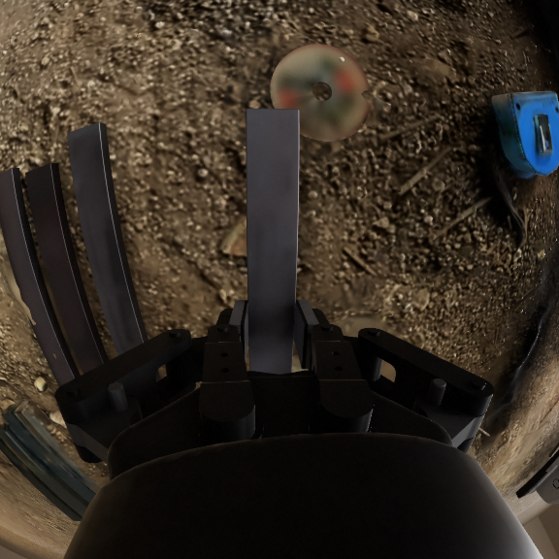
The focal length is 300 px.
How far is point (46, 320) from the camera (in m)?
0.185
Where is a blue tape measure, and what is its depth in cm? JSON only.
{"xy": [540, 131], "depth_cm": 12.0}
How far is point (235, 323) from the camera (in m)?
0.126
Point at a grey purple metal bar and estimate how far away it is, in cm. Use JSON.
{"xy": [277, 318], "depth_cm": 15.6}
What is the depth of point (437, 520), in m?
0.017
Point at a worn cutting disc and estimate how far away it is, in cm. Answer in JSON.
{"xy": [342, 107], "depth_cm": 14.8}
